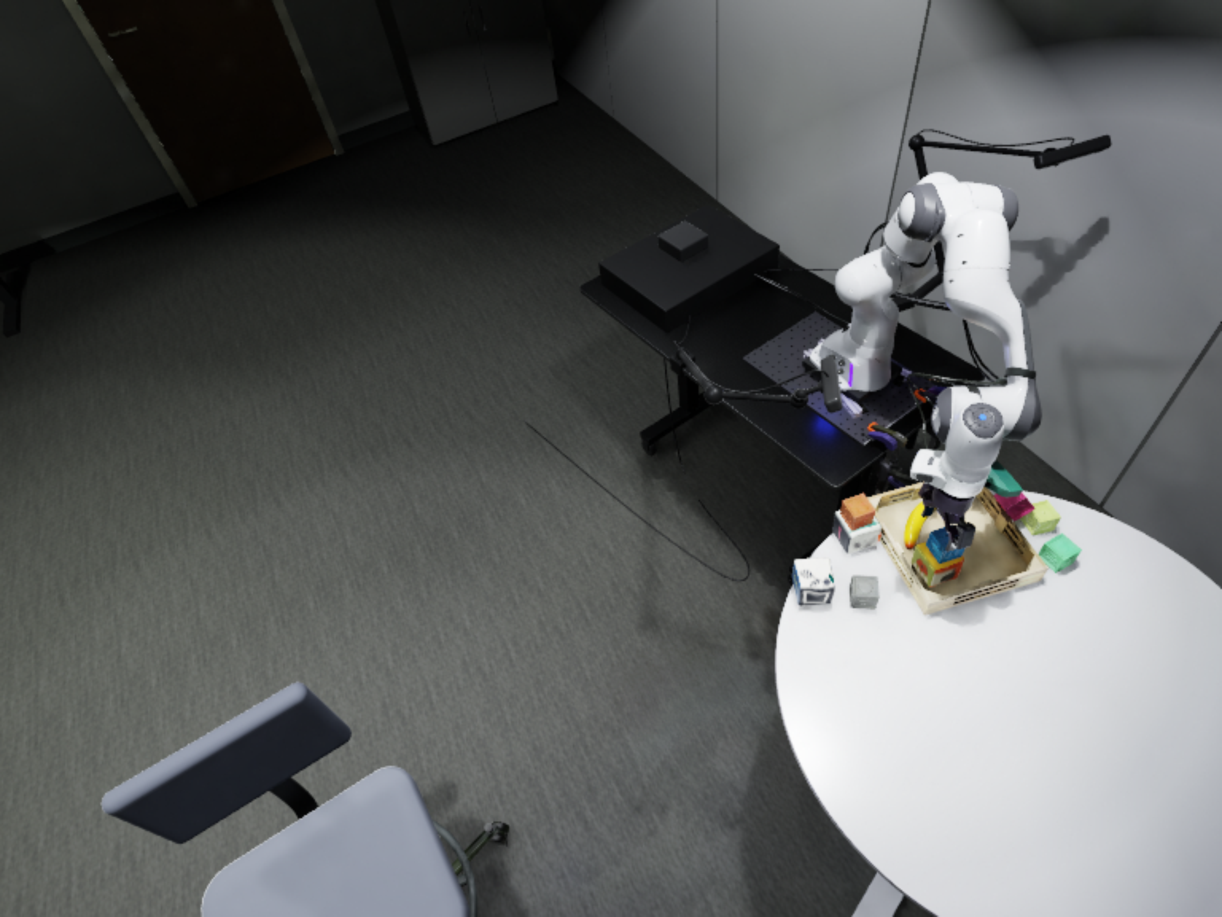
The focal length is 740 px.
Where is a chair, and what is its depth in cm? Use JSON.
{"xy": [381, 870], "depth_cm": 160.5}
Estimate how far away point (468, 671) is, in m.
2.492
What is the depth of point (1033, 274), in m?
2.424
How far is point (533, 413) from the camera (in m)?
3.216
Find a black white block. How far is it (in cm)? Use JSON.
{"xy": [840, 527], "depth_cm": 173.9}
